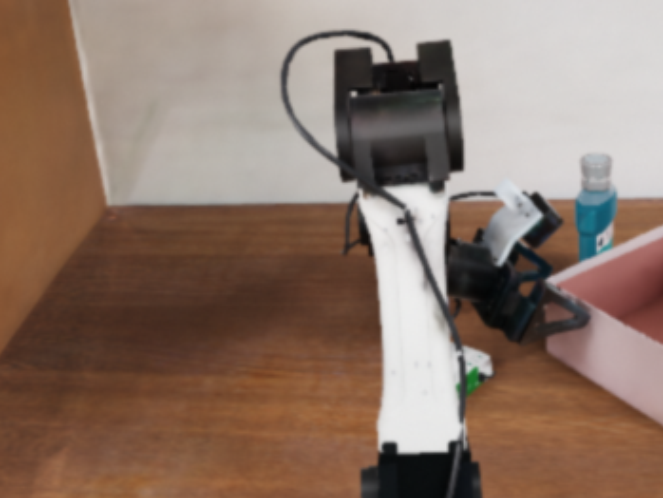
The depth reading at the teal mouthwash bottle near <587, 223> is 1.24 m.
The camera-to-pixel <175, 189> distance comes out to 1.63 m.
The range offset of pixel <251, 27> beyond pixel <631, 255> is 0.24 m.
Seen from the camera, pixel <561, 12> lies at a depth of 1.41 m.
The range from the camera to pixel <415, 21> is 1.45 m.
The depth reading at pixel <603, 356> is 1.15 m.
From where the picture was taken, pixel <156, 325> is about 1.35 m away.
